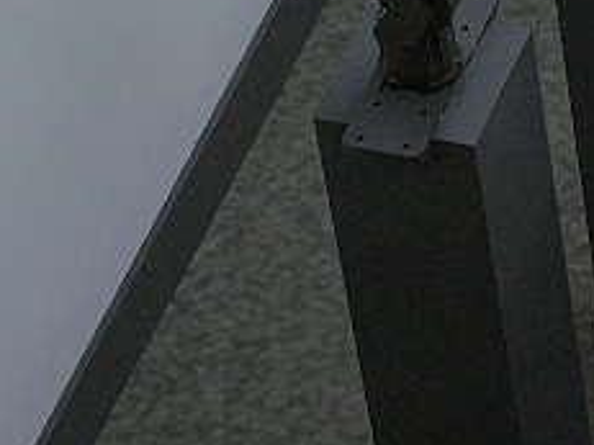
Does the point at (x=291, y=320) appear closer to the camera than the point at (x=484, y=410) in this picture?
No
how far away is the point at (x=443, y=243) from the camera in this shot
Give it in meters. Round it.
~4.5m
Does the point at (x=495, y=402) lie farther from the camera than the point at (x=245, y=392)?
No
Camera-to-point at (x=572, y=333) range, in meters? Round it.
~4.7m
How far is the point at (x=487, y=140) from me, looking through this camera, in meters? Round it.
~4.4m
